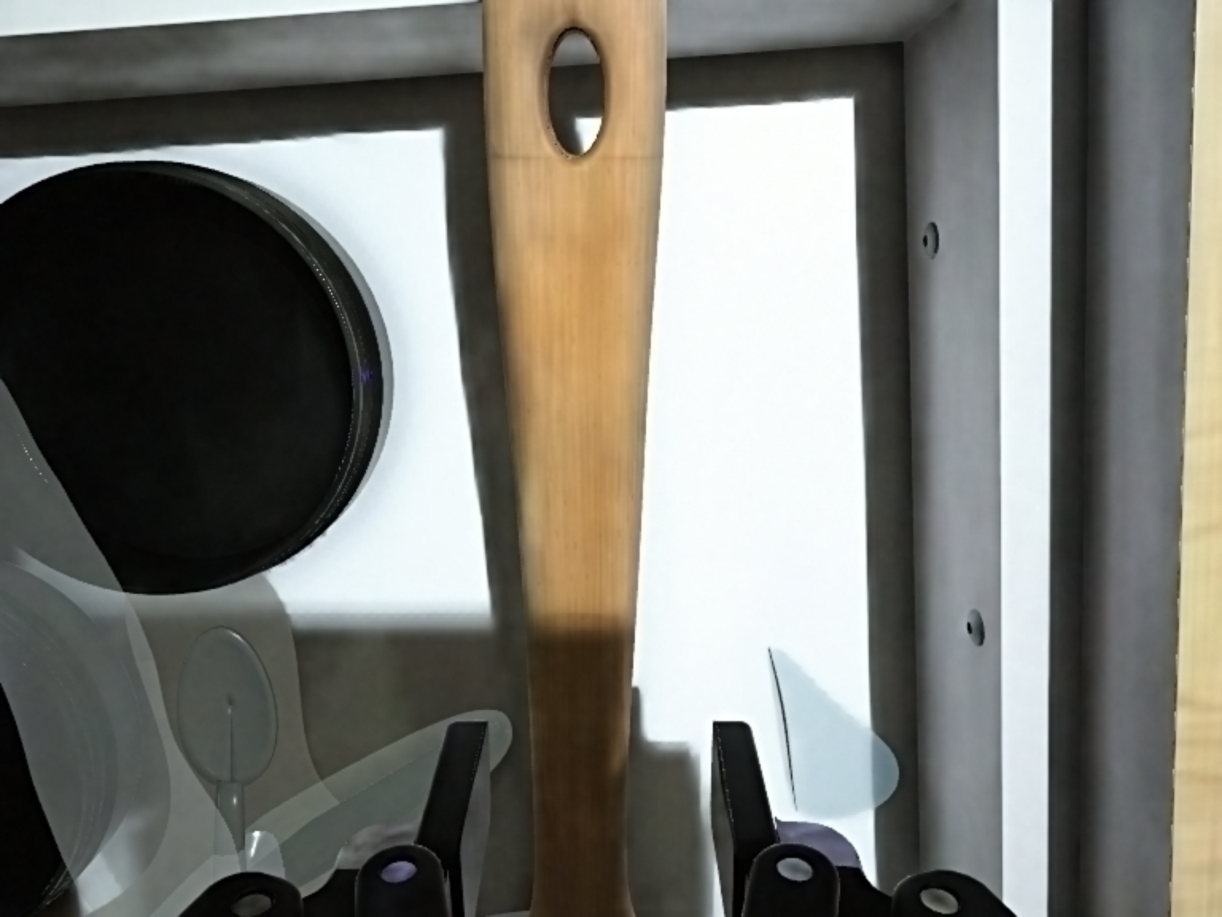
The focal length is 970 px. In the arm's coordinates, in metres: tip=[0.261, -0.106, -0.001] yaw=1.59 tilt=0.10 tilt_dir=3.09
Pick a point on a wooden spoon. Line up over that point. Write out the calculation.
Wooden spoon: at (556, 285)
Going straight down, the gripper lands at: (599, 723)
Offset right in the picture ≈ -0.007 m
Offset up in the picture ≈ 0.087 m
Picture right, in the arm's axes = (cos(yaw), sin(yaw)) = (cos(1.59), sin(1.59)) = (-0.019, 1.000)
Picture up, in the arm's axes = (-sin(yaw), cos(yaw)) = (-1.000, -0.019)
Move = offset right * picture right + offset up * picture up = -0.007 * (-0.019, 1.000) + 0.087 * (-1.000, -0.019) = (-0.087, -0.009) m
Goal = tip + move = (0.261, -0.106) + (-0.087, -0.009) = (0.174, -0.115) m
Distance to move = sqrt((-0.087)^2 + (-0.009)^2) = 0.087 m
Lined up to begin with (within 0.02 m)? 0.087 >= 0.02, so no
